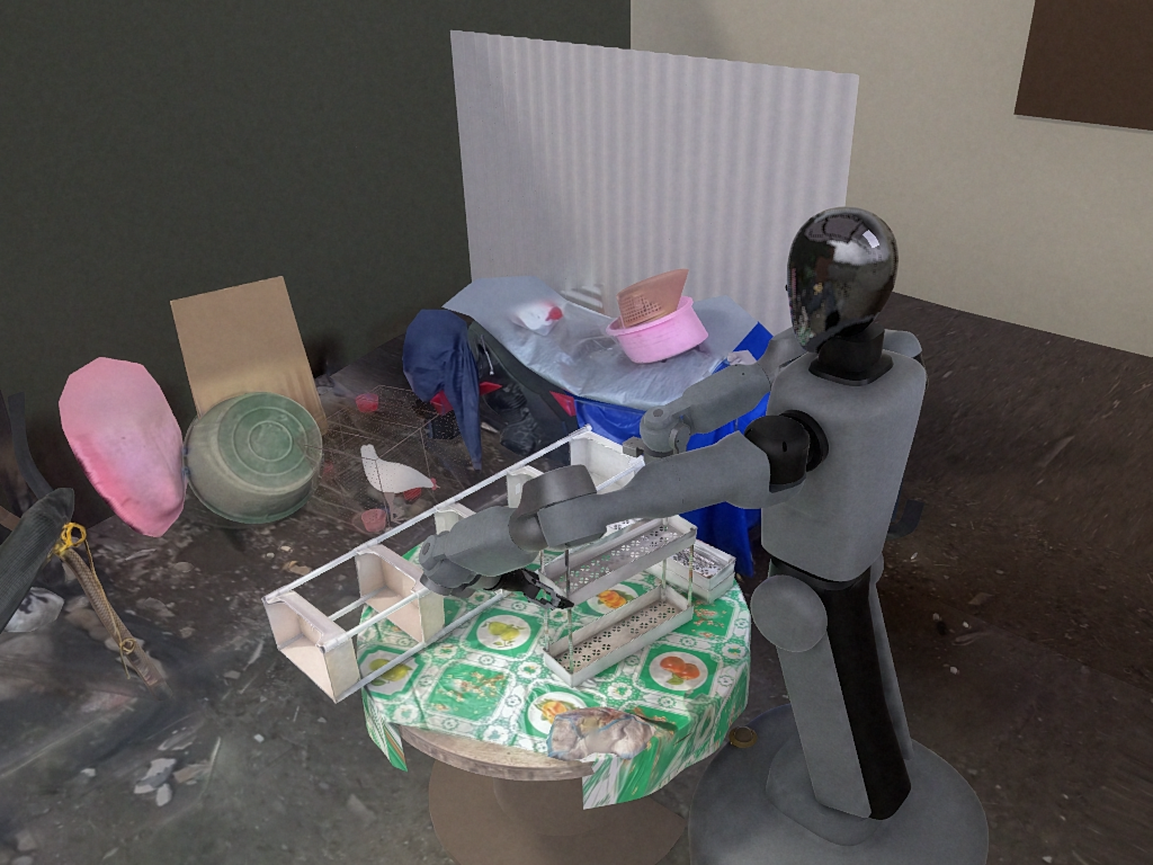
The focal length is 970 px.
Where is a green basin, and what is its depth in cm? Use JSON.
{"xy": [239, 473], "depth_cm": 317.8}
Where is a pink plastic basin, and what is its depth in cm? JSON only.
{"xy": [649, 340], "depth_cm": 285.9}
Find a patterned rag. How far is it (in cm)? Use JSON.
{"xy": [595, 730], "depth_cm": 181.7}
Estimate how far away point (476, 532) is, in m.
1.501
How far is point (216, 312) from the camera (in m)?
3.228
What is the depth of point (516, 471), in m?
2.390
